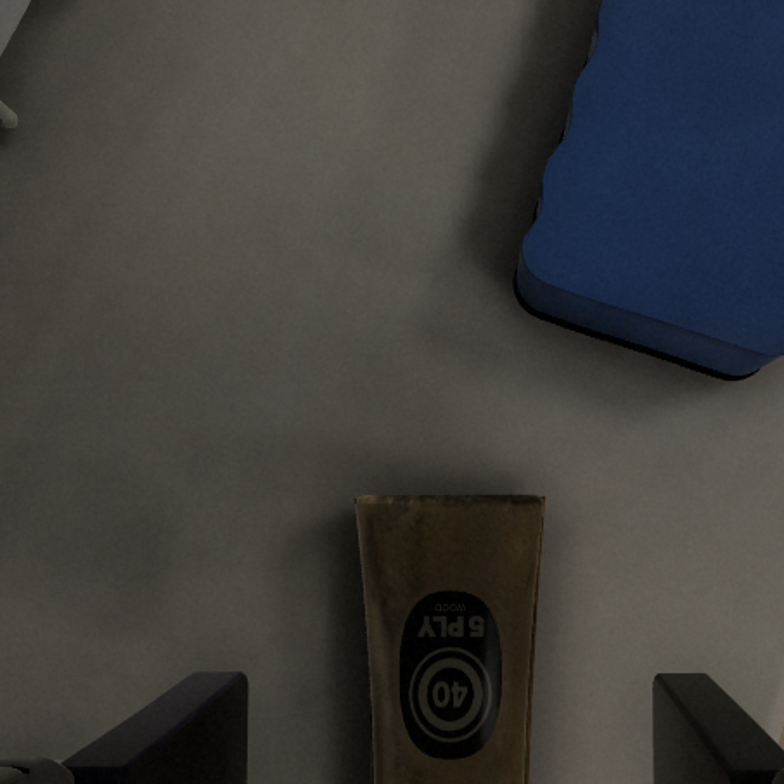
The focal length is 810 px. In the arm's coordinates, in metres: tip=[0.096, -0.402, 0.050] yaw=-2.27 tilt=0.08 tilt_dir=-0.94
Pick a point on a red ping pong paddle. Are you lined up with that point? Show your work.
Red ping pong paddle: pixel (442, 764)
Where the gripper would land: (456, 715)
Offset right in the picture ≈ -0.002 m
Offset up in the picture ≈ -0.008 m
Picture right, in the arm's axes = (cos(yaw), sin(yaw)) = (cos(-2.27), sin(-2.27)) = (-0.644, -0.765)
Picture up, in the arm's axes = (-sin(yaw), cos(yaw)) = (0.765, -0.644)
Move = offset right × picture right + offset up × picture up = -0.002 × (-0.644, -0.765) + (-0.008) × (0.765, -0.644) = (-0.005, 0.007) m
Goal = tip + move = (0.096, -0.402) + (-0.005, 0.007) = (0.091, -0.395) m
Distance to move = √((-0.005)² + 0.007²) = 0.009 m
Lined up (within 0.02 m)? 0.009 < 0.02, so yes
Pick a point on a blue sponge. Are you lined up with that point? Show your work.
Blue sponge: pixel (665, 175)
Where the gripper would land: (456, 715)
Offset right in the picture ≈ 0.036 m
Offset up in the picture ≈ 0.091 m
Picture right, in the arm's axes = (cos(yaw), sin(yaw)) = (cos(-2.27), sin(-2.27)) = (-0.644, -0.765)
Picture up, in the arm's axes = (-sin(yaw), cos(yaw)) = (0.765, -0.644)
Move = offset right × picture right + offset up × picture up = 0.036 × (-0.644, -0.765) + 0.091 × (0.765, -0.644) = (0.046, -0.086) m
Goal = tip + move = (0.096, -0.402) + (0.046, -0.086) = (0.142, -0.488) m
Distance to move = √(0.046² + (-0.086)²) = 0.098 m
Lined up (within 0.02 m)? 0.098 ≥ 0.02, so no
